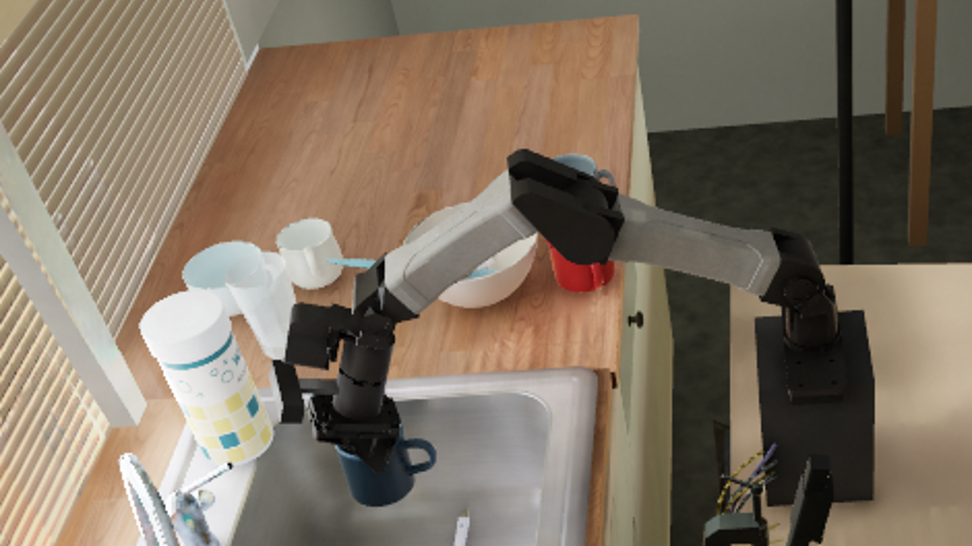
how long is the thing, the white container near column 222, row 422
A rough figure will do.
Answer: 0.2 metres.
Verify: width of the white container near column 222, row 422 > 0.04 metres? Return a boolean.
Answer: True
